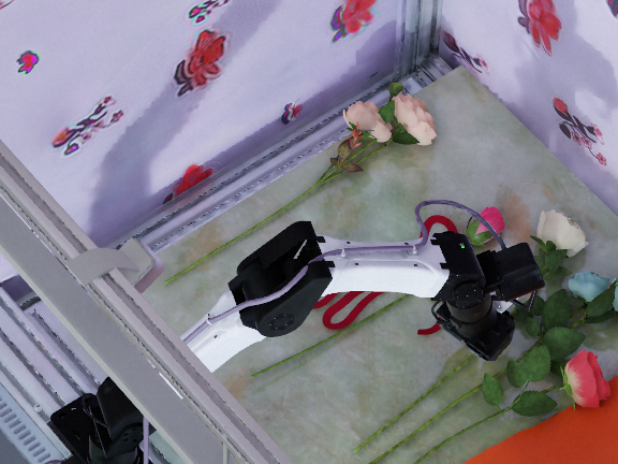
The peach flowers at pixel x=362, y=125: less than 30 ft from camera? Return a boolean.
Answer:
True
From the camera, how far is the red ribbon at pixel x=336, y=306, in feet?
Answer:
Around 14.9 ft.
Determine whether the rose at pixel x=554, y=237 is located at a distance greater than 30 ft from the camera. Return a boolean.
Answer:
False
